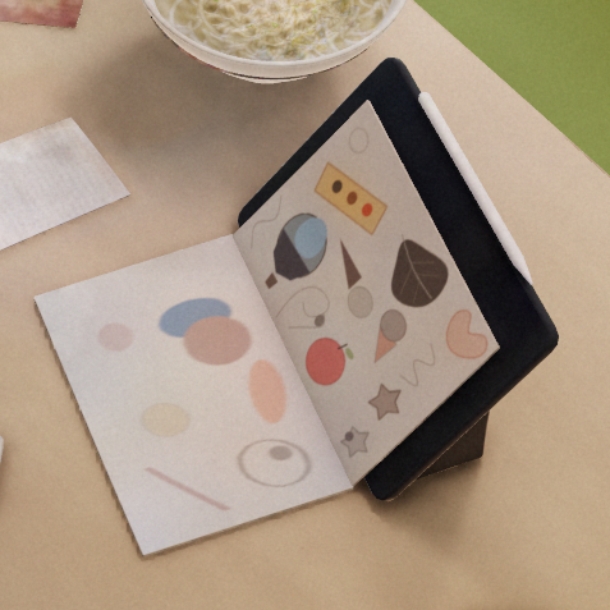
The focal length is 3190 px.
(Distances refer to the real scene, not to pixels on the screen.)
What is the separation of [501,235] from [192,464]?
0.261m

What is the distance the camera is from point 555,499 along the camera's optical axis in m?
2.147

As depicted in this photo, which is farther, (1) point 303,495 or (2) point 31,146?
(2) point 31,146

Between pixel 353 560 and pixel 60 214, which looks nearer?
pixel 353 560

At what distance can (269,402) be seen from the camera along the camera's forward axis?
2.171 metres

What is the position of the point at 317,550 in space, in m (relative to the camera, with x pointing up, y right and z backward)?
(-0.163, 0.008, -2.112)

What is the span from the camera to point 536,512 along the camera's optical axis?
2140 millimetres

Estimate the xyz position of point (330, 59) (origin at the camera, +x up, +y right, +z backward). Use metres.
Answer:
(0.171, 0.018, -2.223)

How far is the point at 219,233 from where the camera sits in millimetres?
2253

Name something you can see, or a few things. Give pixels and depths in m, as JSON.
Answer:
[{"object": "white paper slip", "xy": [53, 188], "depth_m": 2.263}, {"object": "black rectangular slab", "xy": [487, 267], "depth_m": 2.089}, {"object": "white stylus", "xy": [477, 188], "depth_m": 2.100}, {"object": "patterned booklet", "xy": [326, 290], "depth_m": 2.179}]

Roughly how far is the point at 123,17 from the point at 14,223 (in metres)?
0.205

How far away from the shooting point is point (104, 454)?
213.8 cm

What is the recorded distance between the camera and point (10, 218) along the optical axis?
2.246 meters

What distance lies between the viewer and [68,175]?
2.270m

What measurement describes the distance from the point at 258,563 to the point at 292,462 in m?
0.080

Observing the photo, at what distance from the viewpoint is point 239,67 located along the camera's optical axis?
2.221m

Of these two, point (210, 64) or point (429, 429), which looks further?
point (210, 64)

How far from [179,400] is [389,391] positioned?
0.147 metres
